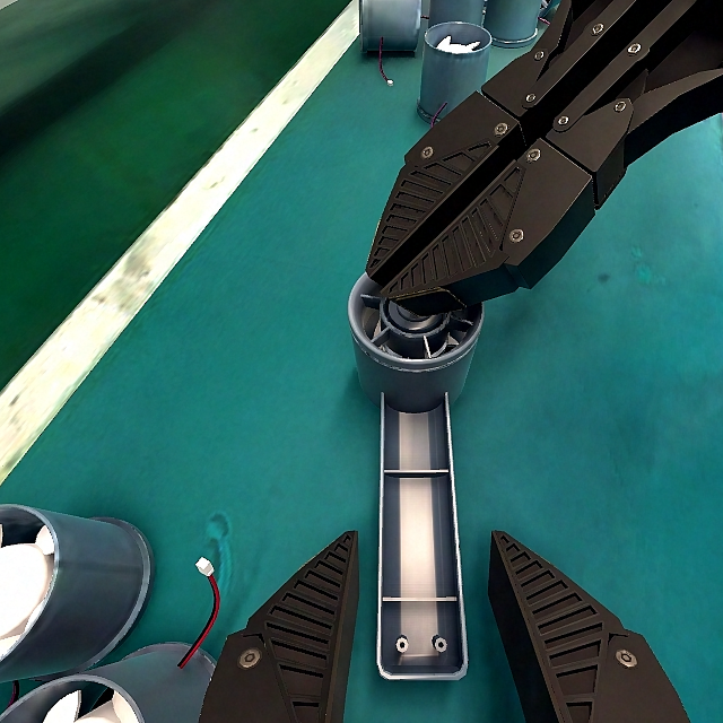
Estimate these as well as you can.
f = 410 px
**Question:** Please tell me how far I should go up or down in the gripper's frame to center on the gray housing located at (415,486).
**Answer:** up: 0.4 cm

**Question:** Is the target, the spot at (290,418), left or right of where the fingers are?
**Answer:** left

**Question:** My camera shows the spot at (38,295); should I move up or down in this frame to point straight at it?
**Answer:** up

